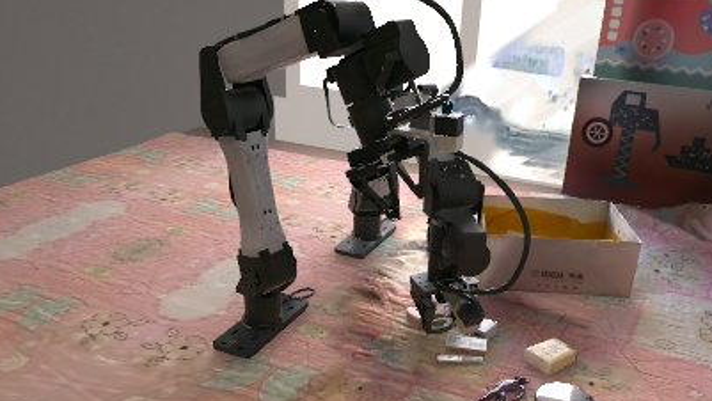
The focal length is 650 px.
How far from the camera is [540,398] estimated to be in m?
0.669

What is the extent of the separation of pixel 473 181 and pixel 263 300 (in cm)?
39.7

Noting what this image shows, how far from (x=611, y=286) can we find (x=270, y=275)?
0.683m

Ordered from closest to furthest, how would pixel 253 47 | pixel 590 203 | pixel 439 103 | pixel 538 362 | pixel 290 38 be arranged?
pixel 439 103, pixel 290 38, pixel 253 47, pixel 538 362, pixel 590 203

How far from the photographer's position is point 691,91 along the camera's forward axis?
1.617m

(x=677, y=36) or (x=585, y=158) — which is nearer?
(x=677, y=36)

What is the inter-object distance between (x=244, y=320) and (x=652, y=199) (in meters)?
1.205

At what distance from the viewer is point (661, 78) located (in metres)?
1.665

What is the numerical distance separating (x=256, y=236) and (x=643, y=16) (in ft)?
3.943

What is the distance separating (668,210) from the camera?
159.9 cm

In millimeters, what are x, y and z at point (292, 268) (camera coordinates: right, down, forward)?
(-105, 114, 1078)

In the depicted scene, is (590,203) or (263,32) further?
(590,203)

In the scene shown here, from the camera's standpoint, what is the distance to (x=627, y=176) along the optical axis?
1750 millimetres

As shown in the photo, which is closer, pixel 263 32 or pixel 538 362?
pixel 263 32

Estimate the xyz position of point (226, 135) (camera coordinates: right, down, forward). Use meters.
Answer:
(-0.194, -0.096, 1.006)

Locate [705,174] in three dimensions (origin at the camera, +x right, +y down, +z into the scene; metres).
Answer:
(0.926, -0.070, 1.657)

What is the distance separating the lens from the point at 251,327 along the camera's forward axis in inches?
43.32

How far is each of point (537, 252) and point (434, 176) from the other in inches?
14.64

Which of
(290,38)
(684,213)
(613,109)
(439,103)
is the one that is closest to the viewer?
(439,103)

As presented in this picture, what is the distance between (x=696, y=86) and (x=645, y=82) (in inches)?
4.98

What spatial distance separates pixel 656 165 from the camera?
1708mm

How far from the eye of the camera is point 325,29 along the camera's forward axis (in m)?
0.819

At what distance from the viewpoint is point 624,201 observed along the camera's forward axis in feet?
5.819
